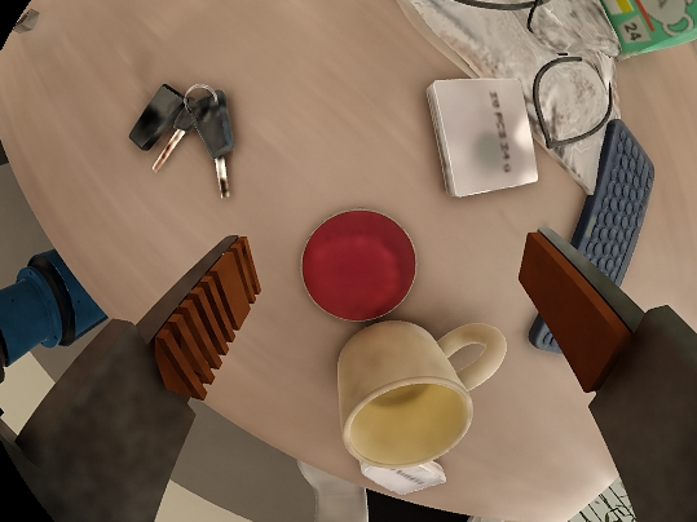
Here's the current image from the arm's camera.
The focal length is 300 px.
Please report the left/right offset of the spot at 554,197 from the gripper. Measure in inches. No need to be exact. 6 in right
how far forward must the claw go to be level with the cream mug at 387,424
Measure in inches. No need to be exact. roughly 3 in
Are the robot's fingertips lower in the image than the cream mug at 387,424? no
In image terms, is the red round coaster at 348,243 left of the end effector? yes
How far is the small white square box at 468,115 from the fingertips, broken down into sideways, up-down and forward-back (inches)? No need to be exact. 2 in right, 1 in up, 7 in forward
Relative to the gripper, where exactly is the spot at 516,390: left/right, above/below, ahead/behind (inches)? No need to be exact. 6 in right, 10 in down, 5 in forward
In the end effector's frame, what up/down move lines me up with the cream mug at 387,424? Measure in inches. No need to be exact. 8 in down
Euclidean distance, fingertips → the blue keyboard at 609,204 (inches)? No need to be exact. roughly 12 in
